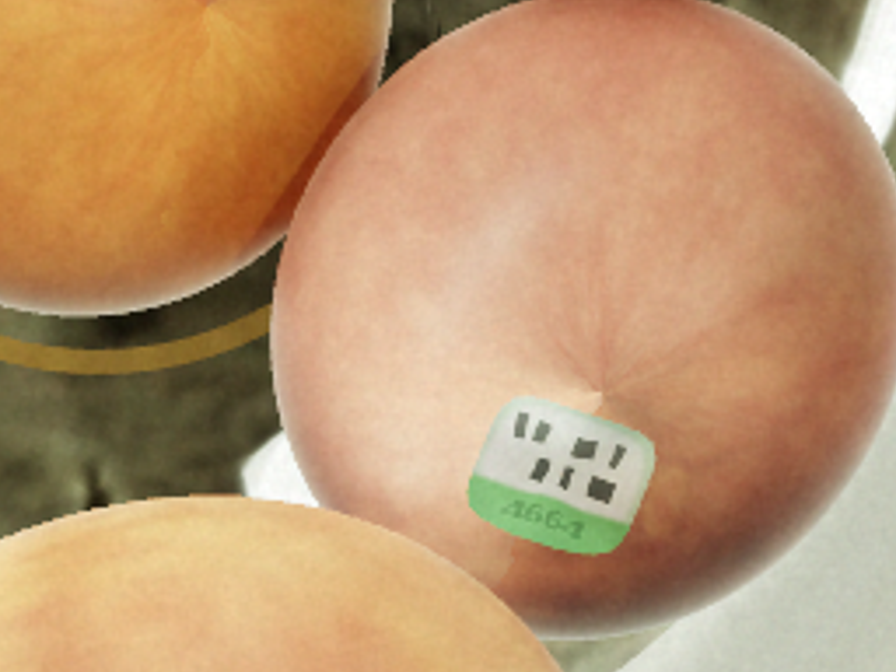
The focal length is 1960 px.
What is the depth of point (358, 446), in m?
0.189
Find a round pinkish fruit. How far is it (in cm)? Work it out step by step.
Position in the image: (691, 383)
Opposite edges: (334, 140), (863, 459)
Span in pixels = √((863 - 334)² + (459 - 140)²) = 618 px
True span ≈ 6.0 cm
Depth = focal length · true span / span in pixels = 1960 · 6.0 / 618 = 19.0 cm
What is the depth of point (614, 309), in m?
0.176
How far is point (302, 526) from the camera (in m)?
0.149
